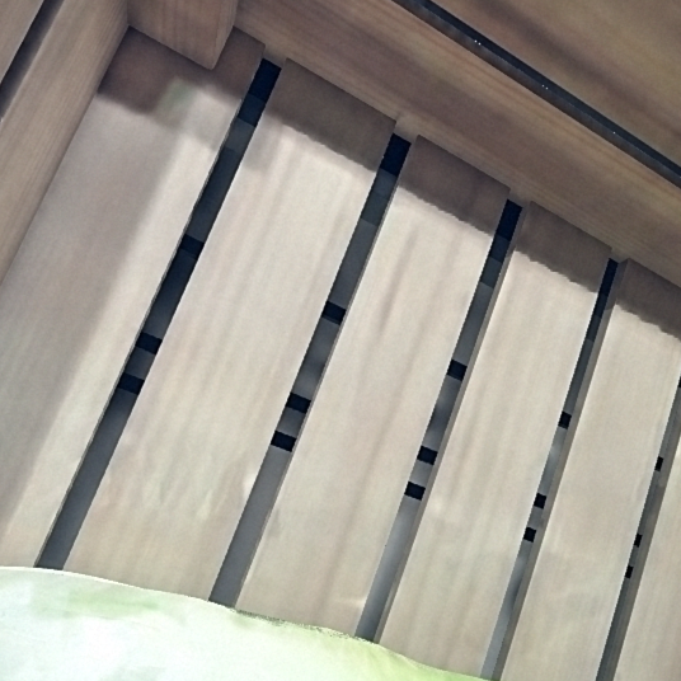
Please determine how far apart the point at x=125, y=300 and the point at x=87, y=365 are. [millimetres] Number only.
33
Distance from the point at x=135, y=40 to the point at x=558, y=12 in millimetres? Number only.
188
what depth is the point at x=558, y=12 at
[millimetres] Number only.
242
